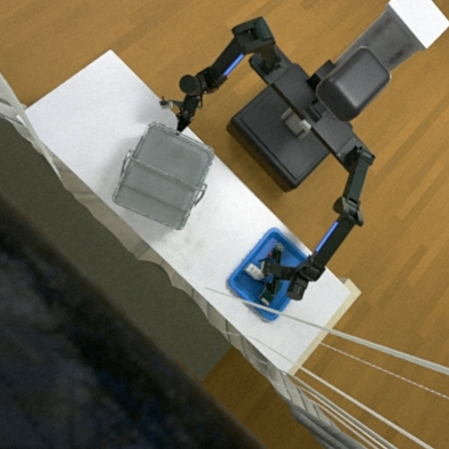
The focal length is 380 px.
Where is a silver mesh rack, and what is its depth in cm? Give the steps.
Location: (152, 179)
Edge pixels: (146, 217), (183, 133)
Size in pixels = √((183 - 146)² + (217 - 133)²) = 92 px
Actual size ≈ 32.9 cm
Distance from the camera = focal length × actual size / size in pixels = 380 × 32.9 / 92 = 135.9 cm
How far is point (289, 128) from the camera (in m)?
2.125
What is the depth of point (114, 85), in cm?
146.5
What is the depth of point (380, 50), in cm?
134.2
